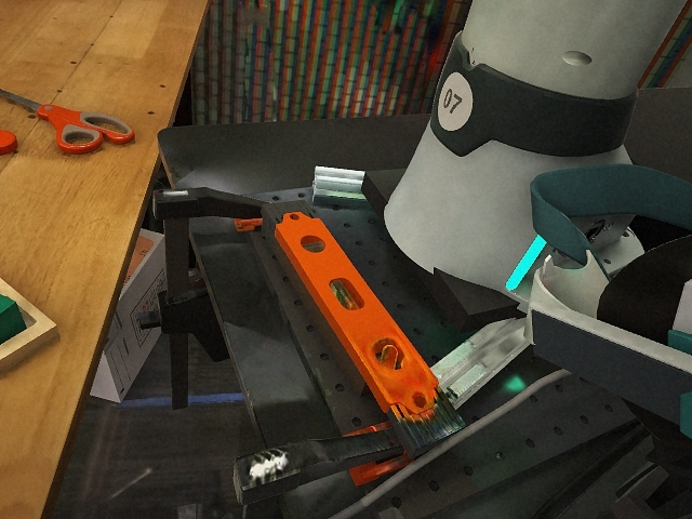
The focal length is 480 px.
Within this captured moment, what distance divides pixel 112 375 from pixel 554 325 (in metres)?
1.159

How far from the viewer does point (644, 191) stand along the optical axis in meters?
0.299

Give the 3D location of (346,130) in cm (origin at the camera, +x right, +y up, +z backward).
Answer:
(0.1, 15.8, -59.1)

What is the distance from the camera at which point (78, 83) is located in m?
0.640

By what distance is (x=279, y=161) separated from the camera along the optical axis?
513mm

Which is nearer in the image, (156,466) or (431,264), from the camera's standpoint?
(431,264)

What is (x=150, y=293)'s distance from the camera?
1.246m

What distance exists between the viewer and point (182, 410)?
1.247m

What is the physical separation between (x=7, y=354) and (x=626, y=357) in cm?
37.0

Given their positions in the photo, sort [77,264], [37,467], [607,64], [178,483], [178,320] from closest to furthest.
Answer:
1. [607,64]
2. [37,467]
3. [77,264]
4. [178,320]
5. [178,483]

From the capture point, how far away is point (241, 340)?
338 mm

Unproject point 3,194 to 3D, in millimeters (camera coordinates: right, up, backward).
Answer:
(-328, 63, -463)

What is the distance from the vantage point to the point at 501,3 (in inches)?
10.25

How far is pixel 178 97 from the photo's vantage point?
2.234 feet

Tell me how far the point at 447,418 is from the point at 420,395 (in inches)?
0.78

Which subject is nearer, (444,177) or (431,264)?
(444,177)

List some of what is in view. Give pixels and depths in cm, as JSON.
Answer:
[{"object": "orange spirit level", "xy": [376, 340], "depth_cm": 30.7}, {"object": "vr headset", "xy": [598, 311], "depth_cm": 20.3}, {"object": "scissors", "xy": [82, 128], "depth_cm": 54.8}]

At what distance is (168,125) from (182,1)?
1.573 ft
